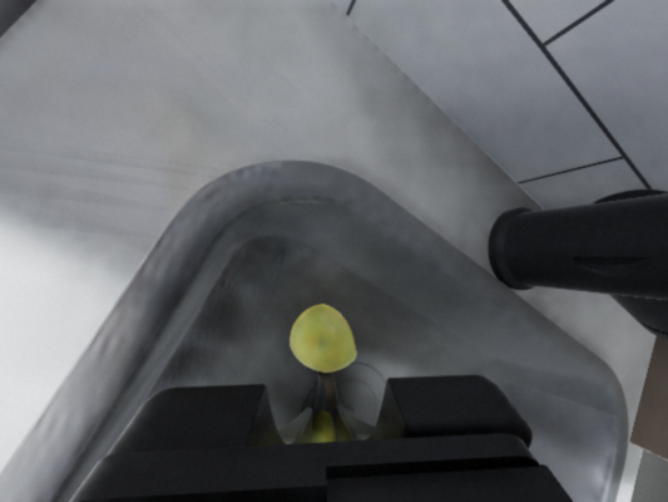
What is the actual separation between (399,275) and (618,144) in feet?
0.28

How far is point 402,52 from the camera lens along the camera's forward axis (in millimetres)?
93

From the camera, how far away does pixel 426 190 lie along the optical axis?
0.10m

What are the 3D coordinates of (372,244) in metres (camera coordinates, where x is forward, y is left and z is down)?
(0.103, -0.015, -0.003)

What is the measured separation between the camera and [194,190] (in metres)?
0.07

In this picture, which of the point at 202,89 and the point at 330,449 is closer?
the point at 330,449

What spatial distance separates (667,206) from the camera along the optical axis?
7.1cm

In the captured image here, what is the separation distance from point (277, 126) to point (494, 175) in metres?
0.10

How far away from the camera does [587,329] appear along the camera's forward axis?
0.14m

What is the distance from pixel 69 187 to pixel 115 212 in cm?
1.1

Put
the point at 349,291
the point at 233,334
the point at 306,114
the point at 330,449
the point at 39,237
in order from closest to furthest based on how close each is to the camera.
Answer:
the point at 330,449 < the point at 39,237 < the point at 306,114 < the point at 233,334 < the point at 349,291

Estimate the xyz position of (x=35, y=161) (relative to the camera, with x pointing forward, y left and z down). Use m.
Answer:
(0.061, 0.070, -0.021)

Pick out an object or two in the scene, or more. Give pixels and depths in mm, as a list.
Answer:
- yellow green spoon (328, 352): 112 mm

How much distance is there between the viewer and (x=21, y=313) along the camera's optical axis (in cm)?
6.0

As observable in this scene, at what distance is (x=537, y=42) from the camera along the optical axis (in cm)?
7.2

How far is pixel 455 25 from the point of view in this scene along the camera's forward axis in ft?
0.26

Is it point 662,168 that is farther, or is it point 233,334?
point 233,334
